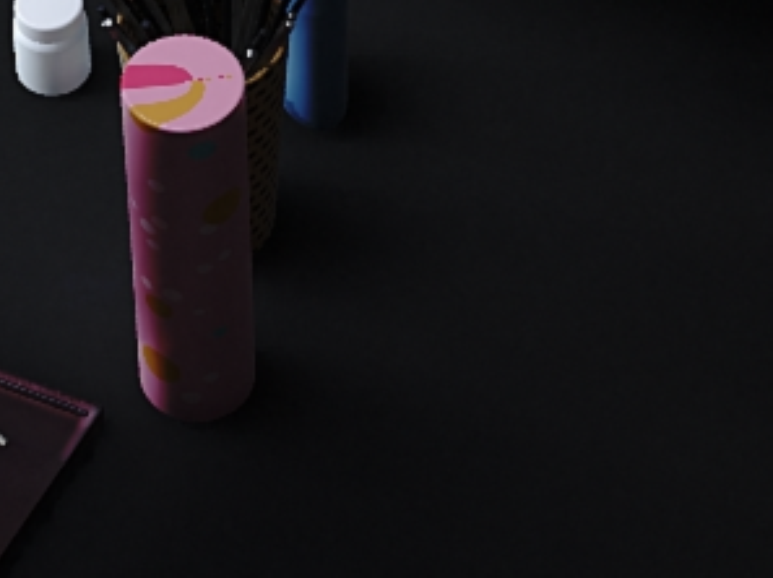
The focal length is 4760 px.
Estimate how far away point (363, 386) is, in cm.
205.7
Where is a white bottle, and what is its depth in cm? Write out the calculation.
Pixel: (35, 61)
Endpoints: (15, 58), (90, 51)
Size in the image = √((90 − 15)² + (58 − 51)²) = 75 px
Real size ≈ 3.4 cm
Distance from the camera = focal length × real size ÷ size in the image = 4760 × 3.4 ÷ 75 = 215.8 cm
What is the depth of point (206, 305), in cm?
198.4
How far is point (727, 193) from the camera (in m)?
2.116
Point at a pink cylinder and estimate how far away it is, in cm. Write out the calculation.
Pixel: (196, 217)
Endpoints: (130, 232), (249, 225)
Size in the image = √((249 − 130)² + (232 − 225)²) = 119 px
Real size ≈ 4.9 cm
Distance from the camera = focal length × real size ÷ size in the image = 4760 × 4.9 ÷ 119 = 196.0 cm
